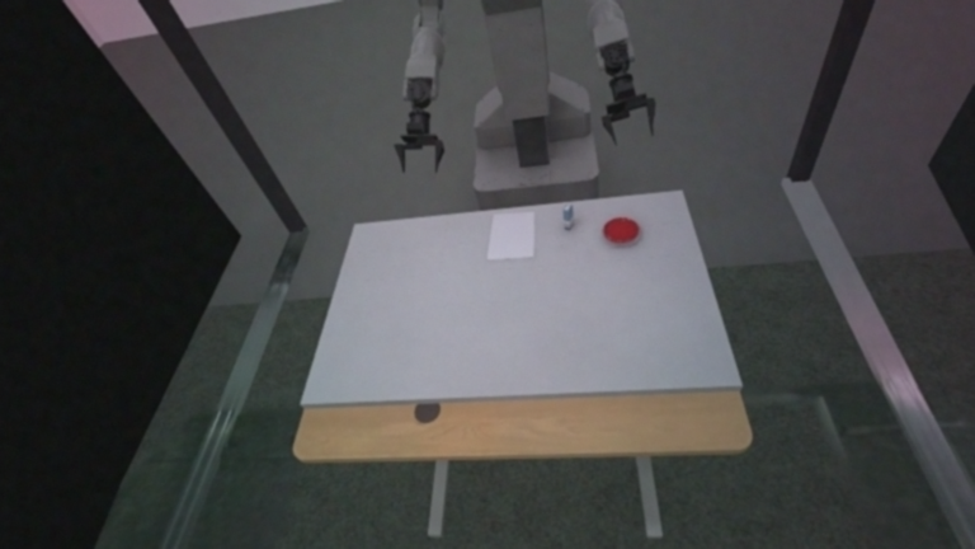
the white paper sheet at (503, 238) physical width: 10.3 centimeters
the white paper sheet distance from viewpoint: 118.3 centimeters
